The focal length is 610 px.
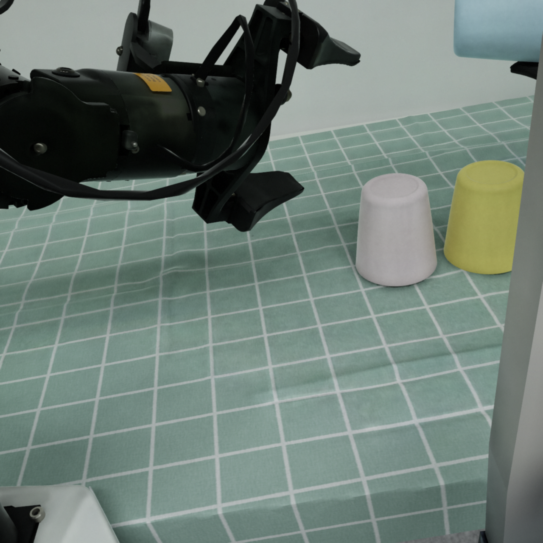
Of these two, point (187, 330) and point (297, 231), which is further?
point (297, 231)

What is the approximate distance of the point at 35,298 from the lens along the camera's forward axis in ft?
2.010

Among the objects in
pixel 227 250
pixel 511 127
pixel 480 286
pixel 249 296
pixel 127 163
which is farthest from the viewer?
pixel 511 127

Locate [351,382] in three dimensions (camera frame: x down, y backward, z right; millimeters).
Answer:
(84, -461, 61)

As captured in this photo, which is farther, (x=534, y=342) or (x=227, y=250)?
(x=227, y=250)

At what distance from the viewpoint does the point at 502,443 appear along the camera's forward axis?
204 mm

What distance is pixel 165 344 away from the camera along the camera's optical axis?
52.7cm

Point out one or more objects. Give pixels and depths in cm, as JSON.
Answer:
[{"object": "pink cup", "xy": [390, 219], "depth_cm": 51.6}]

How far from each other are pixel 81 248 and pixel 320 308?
0.305 metres

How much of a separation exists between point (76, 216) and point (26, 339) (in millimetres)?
232

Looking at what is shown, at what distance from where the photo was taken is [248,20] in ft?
2.582

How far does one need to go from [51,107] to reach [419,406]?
1.024 feet

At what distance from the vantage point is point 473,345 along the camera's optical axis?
0.475m

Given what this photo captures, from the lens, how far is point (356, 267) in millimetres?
574

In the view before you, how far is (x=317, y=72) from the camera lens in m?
0.829

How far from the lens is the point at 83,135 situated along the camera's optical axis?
0.928 ft

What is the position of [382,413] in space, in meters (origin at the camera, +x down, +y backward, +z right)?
(0.102, -0.432, 0.079)

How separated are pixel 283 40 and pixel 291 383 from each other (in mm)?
249
